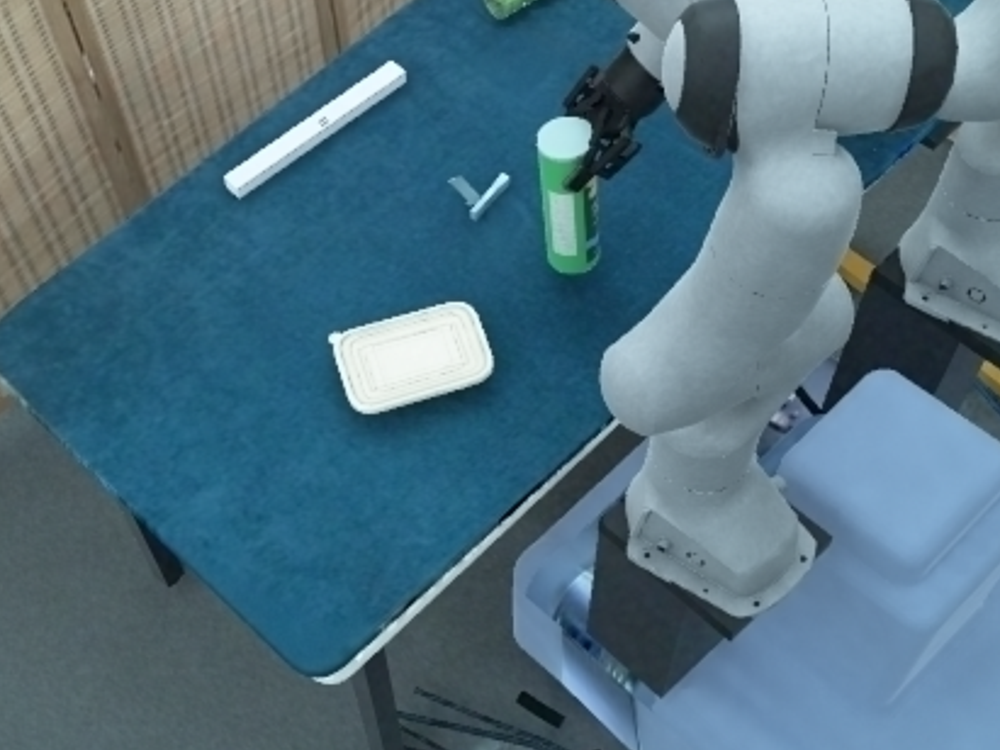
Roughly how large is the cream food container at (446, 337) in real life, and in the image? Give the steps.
True size ≈ 18.8 cm
Edges: (341, 377), (486, 337)
Size in the image = √((486 - 341)² + (377 - 337)²) = 150 px
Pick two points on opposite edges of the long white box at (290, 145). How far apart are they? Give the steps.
True size ≈ 31.4 cm
Edges: (228, 189), (403, 68)
Size in the image = √((403 - 228)² + (189 - 68)²) = 213 px
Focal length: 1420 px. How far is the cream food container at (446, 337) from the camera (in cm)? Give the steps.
Distance from the camera = focal length × true size / size in the image = 1420 × 18.8 / 150 = 178.0 cm
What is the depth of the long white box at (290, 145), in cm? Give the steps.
Distance from the camera = focal length × true size / size in the image = 1420 × 31.4 / 213 = 209.3 cm
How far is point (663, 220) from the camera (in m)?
1.882
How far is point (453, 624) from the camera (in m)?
2.412
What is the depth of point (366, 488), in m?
1.746
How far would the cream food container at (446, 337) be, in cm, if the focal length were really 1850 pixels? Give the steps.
Distance from the camera = focal length × true size / size in the image = 1850 × 18.8 / 150 = 231.9 cm
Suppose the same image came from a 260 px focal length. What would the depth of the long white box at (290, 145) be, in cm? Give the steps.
Distance from the camera = focal length × true size / size in the image = 260 × 31.4 / 213 = 38.3 cm
